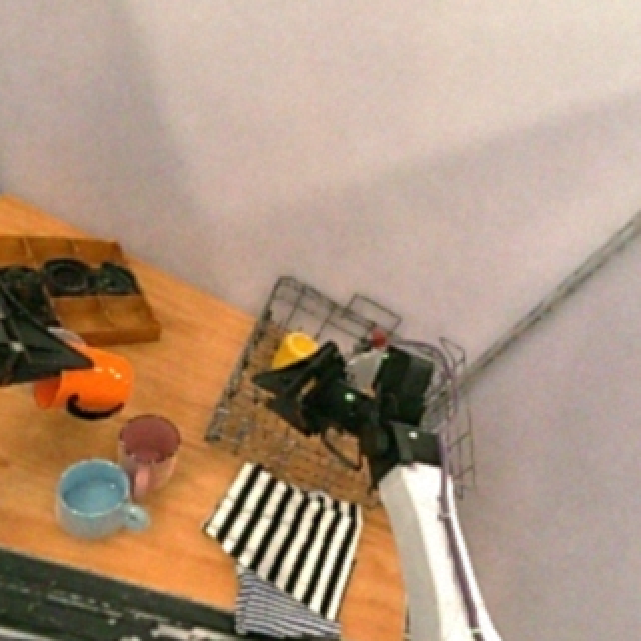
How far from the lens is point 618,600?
403 millimetres

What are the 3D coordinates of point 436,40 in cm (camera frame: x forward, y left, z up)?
(77.0, -18.6, 37.5)

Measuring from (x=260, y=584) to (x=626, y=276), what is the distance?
2.835 ft

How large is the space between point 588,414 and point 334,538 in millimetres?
515

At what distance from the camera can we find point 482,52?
30.01 inches

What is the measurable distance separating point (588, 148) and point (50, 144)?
3.345 feet

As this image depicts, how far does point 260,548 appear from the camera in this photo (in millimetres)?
623

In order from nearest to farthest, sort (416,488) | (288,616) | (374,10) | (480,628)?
(480,628), (416,488), (288,616), (374,10)

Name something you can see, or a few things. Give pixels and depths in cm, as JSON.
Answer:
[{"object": "pink cup", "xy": [144, 440], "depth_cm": 67.7}, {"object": "brown wooden compartment box", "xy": [120, 314], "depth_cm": 91.8}, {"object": "black rolled cloth", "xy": [64, 276], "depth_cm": 88.5}, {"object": "orange cup", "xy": [84, 404], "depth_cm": 49.8}, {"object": "light blue cup", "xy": [84, 494], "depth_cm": 60.0}, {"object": "grey wire dish rack", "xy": [256, 342], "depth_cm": 97.6}]

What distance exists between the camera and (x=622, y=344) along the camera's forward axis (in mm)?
669

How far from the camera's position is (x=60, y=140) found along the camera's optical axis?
0.984m

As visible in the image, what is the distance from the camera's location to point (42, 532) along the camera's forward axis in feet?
1.782

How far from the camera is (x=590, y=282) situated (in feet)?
2.765

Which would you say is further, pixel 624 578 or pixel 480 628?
pixel 624 578

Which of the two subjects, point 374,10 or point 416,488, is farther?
point 374,10

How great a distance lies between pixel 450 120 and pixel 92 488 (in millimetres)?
861

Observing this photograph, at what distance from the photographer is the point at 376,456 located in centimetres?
37.9

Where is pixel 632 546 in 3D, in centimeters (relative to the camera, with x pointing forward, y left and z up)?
(43.5, -42.2, -30.7)
